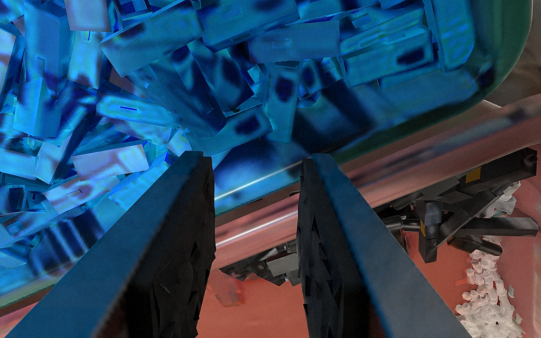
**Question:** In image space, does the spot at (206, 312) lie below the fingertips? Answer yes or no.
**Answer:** Yes.

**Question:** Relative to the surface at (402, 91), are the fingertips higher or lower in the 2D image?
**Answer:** Lower.

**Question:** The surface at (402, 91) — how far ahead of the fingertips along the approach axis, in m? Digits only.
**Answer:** 0.041

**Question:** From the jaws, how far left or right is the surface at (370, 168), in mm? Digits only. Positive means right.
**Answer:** +33

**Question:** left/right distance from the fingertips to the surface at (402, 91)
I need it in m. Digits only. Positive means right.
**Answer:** +0.045

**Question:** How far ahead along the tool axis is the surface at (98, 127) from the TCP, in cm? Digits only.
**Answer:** 5.3

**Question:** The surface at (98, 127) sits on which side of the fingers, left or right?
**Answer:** left

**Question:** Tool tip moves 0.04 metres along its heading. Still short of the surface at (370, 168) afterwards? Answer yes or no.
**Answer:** No.

